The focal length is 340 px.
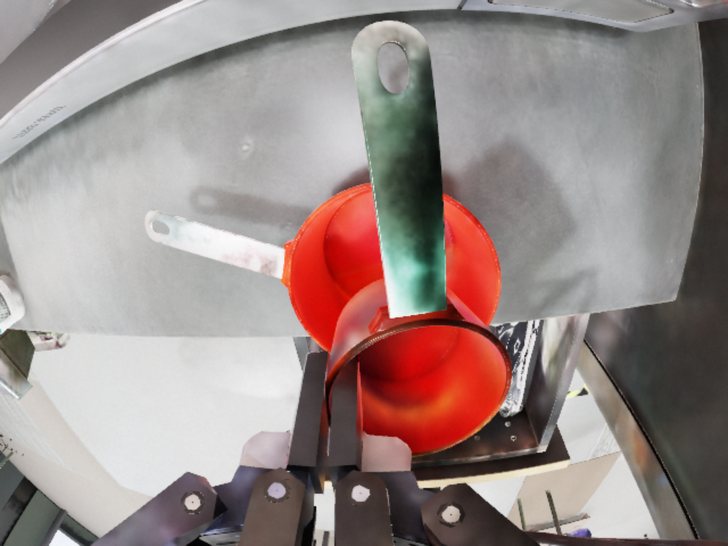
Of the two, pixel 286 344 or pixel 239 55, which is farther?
pixel 286 344

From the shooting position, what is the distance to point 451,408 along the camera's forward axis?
0.381ft

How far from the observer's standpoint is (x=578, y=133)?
15.0cm

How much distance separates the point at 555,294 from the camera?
19.2cm

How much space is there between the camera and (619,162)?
0.153 meters

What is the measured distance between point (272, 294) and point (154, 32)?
0.157m

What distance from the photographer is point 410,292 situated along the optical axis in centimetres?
8.0

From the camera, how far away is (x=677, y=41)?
112 mm

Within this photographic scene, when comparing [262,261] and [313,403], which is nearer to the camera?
[313,403]

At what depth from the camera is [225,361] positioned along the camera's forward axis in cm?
137.3

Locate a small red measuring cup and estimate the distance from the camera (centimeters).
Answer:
[416,352], 13.0 centimeters

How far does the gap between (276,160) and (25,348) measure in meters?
0.458

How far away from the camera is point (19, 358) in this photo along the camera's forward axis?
281mm

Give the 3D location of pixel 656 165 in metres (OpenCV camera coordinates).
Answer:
(0.180, -0.066, 0.149)

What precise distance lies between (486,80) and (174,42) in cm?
14.3

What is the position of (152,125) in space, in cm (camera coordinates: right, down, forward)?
(-12.5, -8.7, 16.3)

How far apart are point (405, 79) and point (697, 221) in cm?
22.3

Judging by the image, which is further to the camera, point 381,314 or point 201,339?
point 201,339
